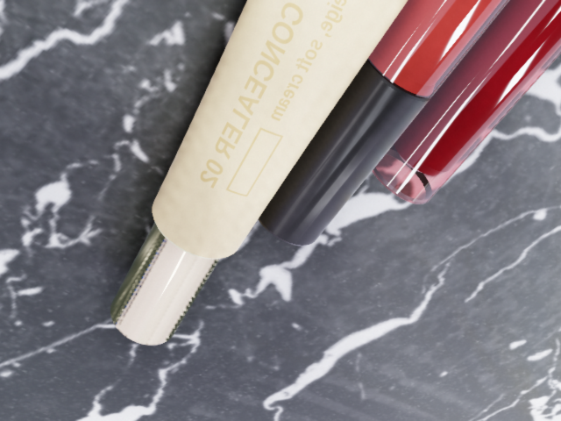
Seen from the camera, the beige makeup tube located at <209, 203> lies at a depth of 14.3 cm.
Of the spot at pixel <432, 247> and the spot at pixel <222, 25>, the one sitting further away is the spot at pixel <432, 247>.
Measured from the camera, the spot at pixel <332, 160> is 14.5 cm away.
Of the two, the spot at pixel <136, 90> and the spot at pixel <400, 345>, the one nearest the camera is the spot at pixel <136, 90>.
Of the spot at pixel <512, 219> and the spot at pixel <38, 39>, the more remote from the camera is the spot at pixel <512, 219>.
Between the beige makeup tube located at <209, 203> and the spot at pixel <400, 345>, the distance is 9.5 cm.
Taking depth into account, the spot at pixel <432, 247> and the spot at pixel <222, 25> are 8.1 cm apart.
